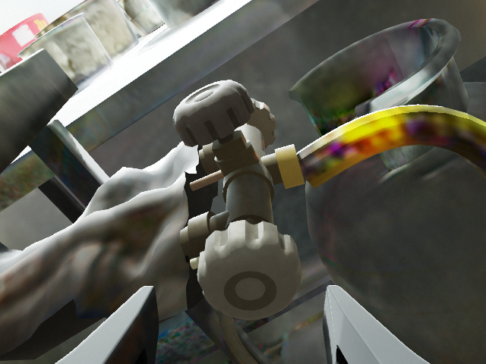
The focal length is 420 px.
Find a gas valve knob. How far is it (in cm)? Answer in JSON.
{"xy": [270, 268], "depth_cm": 10.9}
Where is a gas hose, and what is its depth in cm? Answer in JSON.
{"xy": [448, 136], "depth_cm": 15.3}
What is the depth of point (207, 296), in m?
0.115
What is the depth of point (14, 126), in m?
0.276
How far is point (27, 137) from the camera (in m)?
0.283
